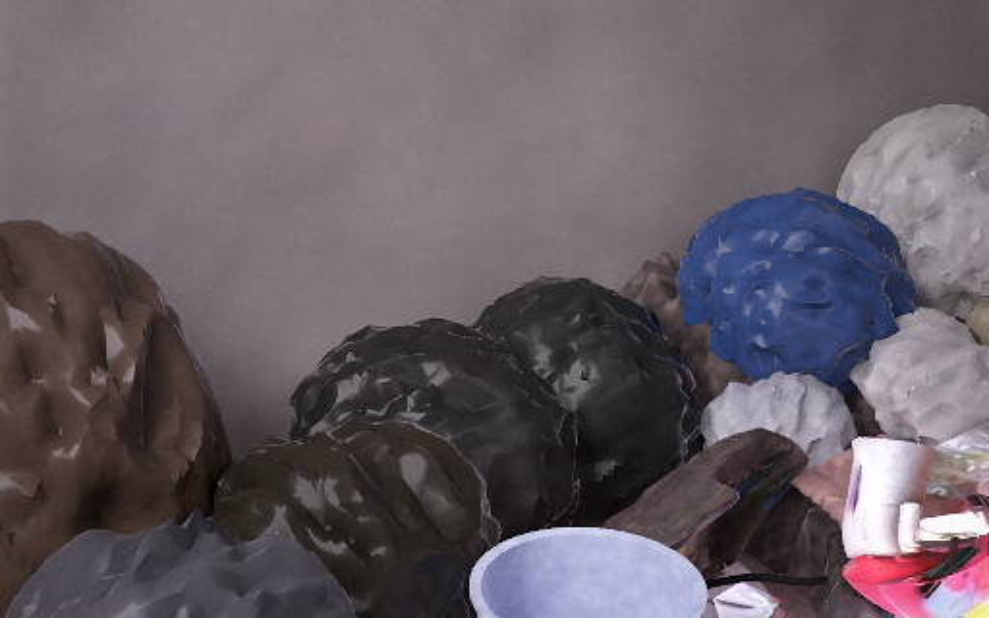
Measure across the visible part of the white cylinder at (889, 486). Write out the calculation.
Physical size ≈ 14.5 cm
Edge pixels: (881, 554), (895, 440)
Apparent size = √((895 − 881)² + (554 − 440)²) = 115 px
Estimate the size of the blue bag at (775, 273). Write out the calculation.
Physical size ≈ 29.2 cm
Edge pixels: (704, 222), (873, 342)
Apparent size = √((873 − 704)² + (342 − 222)²) = 207 px
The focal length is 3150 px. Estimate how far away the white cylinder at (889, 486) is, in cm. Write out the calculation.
Depth = focal length × physical size ÷ apparent size = 3150 × 14.5 ÷ 115 = 397.2 cm
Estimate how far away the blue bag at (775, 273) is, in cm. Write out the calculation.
Depth = focal length × physical size ÷ apparent size = 3150 × 29.2 ÷ 207 = 444.3 cm
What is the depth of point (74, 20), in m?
3.79
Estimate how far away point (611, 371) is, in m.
4.05
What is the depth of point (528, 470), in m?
3.87
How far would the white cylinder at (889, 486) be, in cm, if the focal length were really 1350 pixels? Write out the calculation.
Depth = focal length × physical size ÷ apparent size = 1350 × 14.5 ÷ 115 = 170.2 cm
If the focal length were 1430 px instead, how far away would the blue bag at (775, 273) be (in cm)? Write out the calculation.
Depth = focal length × physical size ÷ apparent size = 1430 × 29.2 ÷ 207 = 201.7 cm
